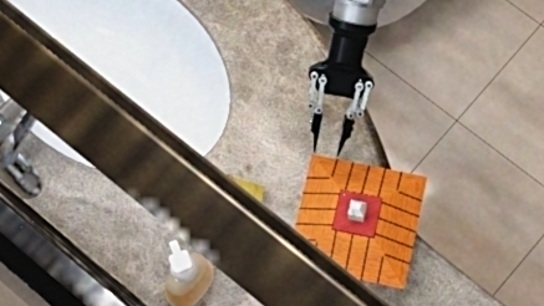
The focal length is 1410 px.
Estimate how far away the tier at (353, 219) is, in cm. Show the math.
Actual size ≈ 17.2 cm
Opposite edges: (298, 208), (415, 233)
Apparent size = √((415 − 298)² + (233 − 208)²) = 120 px
Distance from the camera = focal length × actual size ÷ apparent size = 1410 × 17.2 ÷ 120 = 202.1 cm
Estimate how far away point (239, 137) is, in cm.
224.3
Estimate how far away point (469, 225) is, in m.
3.000
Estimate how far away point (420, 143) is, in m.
3.066
